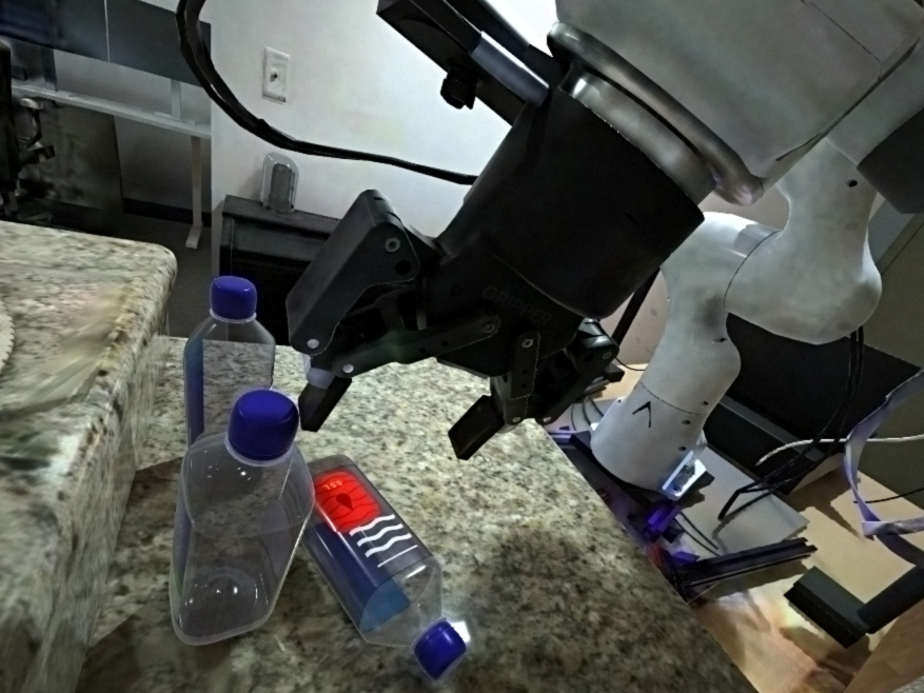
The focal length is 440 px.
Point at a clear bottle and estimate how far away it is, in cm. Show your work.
Position in the image: (255, 525)
Endpoints: (173, 534), (297, 548)
Size in pixels = √((297 - 173)² + (548 - 534)²) = 125 px
Actual size ≈ 6.5 cm
Distance from the camera = focal length · actual size / size in pixels = 440 · 6.5 / 125 = 22.9 cm
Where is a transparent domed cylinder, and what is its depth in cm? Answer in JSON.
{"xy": [284, 199], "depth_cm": 143.6}
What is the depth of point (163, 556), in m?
0.320
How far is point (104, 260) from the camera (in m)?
0.425
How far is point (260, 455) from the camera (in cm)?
20.1
